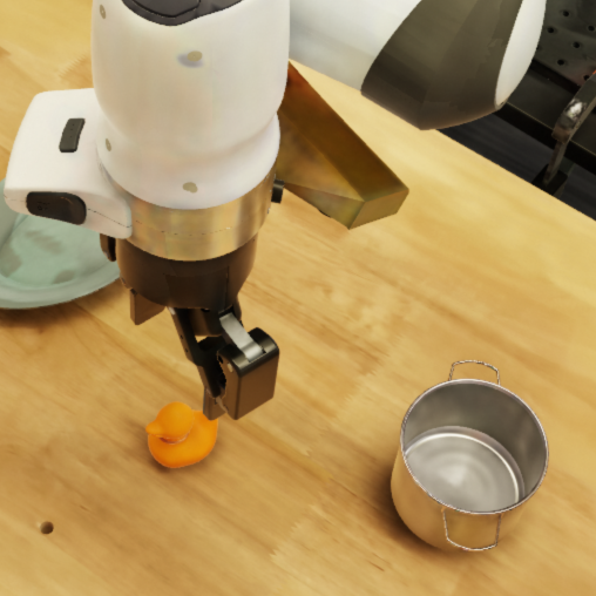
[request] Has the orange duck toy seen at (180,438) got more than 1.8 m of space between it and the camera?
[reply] no
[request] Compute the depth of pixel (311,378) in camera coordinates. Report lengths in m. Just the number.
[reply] 1.034
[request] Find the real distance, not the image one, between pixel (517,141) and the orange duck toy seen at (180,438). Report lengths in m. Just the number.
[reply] 1.262
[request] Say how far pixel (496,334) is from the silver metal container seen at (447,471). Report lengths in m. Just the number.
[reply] 0.120
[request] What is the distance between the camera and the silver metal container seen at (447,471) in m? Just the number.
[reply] 1.000
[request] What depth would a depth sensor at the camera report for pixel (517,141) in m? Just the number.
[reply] 2.121
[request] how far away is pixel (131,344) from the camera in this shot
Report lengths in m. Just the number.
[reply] 1.038
